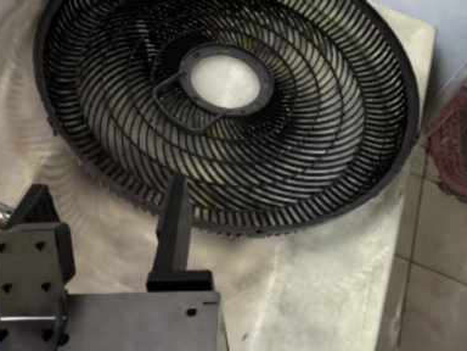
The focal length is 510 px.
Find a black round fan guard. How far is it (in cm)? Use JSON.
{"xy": [180, 49], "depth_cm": 72.2}
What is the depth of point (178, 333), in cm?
18.1
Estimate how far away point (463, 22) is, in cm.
83.1
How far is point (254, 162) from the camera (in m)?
0.64
